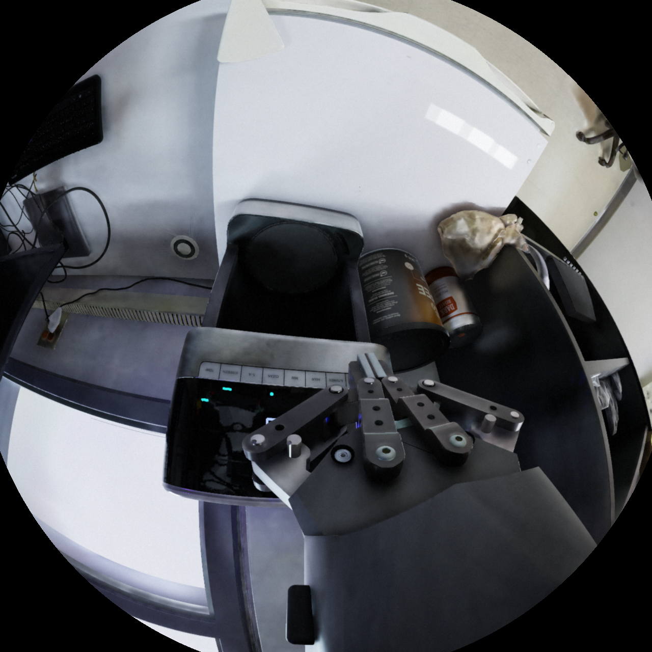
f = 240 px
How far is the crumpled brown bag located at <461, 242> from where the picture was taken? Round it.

13 inches

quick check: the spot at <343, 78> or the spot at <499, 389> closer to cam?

the spot at <343, 78>

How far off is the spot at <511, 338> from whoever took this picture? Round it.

13 inches

